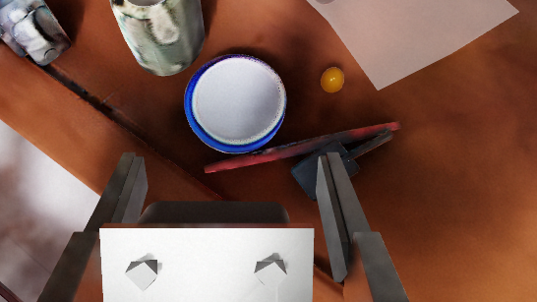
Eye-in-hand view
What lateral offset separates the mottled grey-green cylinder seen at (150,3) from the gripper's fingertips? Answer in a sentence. For the fingers to line up with the mottled grey-green cylinder seen at (150,3), the hand should shift 3.9 cm to the left.
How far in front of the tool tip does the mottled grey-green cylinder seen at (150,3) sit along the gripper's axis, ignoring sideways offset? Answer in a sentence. The remaining forward travel before the fingers are even with the mottled grey-green cylinder seen at (150,3) is 8.2 cm.
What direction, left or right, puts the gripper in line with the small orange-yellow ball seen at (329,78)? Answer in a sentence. Horizontally, the small orange-yellow ball seen at (329,78) is offset from the gripper to the right.
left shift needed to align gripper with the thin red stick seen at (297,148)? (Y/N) N
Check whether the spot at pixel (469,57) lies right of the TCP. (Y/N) Y
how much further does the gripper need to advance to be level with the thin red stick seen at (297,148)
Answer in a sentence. The approach depth from the fingertips to the thin red stick seen at (297,148) is about 4.1 cm.
